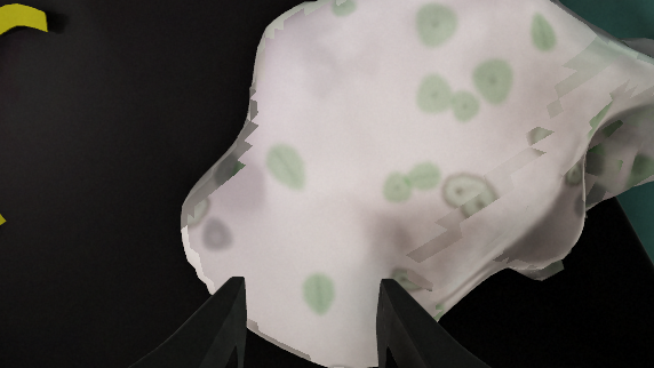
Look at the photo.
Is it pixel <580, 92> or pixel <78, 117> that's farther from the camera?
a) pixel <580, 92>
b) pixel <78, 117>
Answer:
b
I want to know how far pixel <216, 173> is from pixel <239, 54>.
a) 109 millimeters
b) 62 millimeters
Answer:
b
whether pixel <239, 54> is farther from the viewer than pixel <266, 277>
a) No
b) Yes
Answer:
b
